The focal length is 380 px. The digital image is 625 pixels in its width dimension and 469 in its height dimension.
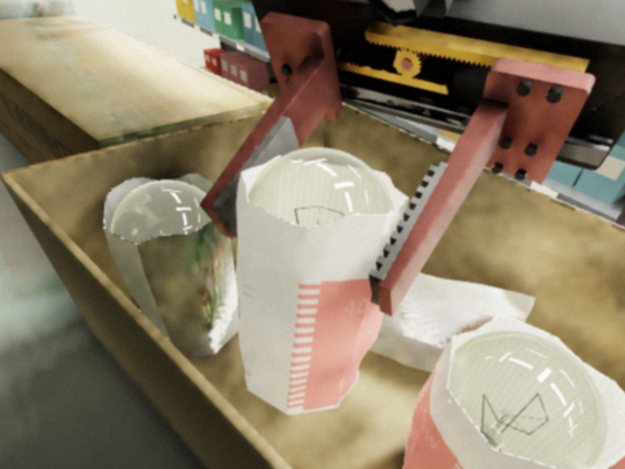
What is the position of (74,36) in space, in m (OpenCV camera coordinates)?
(-0.208, -0.171, 0.365)

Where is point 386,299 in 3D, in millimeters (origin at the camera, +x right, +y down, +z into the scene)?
(20, 17, 95)

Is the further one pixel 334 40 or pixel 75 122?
pixel 75 122

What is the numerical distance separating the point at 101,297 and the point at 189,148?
0.313 feet

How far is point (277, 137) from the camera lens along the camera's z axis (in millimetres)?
128

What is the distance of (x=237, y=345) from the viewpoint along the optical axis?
0.667ft

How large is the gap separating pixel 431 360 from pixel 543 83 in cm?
12.1

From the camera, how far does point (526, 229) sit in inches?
7.16

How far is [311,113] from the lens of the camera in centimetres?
14.6

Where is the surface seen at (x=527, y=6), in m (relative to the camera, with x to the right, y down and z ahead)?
(0.064, -0.066, 0.115)

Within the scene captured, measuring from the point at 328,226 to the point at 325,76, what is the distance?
0.077m

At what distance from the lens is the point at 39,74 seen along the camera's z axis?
27.7cm

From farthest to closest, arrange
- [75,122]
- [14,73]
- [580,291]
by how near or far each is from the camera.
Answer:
[14,73], [75,122], [580,291]

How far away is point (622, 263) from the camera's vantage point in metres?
0.157

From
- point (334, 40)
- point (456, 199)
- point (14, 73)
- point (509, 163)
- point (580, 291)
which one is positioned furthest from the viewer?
point (14, 73)

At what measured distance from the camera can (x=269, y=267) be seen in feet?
0.331

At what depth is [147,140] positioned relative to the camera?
0.593 ft

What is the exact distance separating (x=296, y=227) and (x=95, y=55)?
314 mm

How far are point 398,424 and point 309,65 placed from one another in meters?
0.158

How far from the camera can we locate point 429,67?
13.7 centimetres

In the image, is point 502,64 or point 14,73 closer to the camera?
point 502,64

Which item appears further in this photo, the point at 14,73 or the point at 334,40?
the point at 14,73

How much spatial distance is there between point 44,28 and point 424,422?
456 millimetres
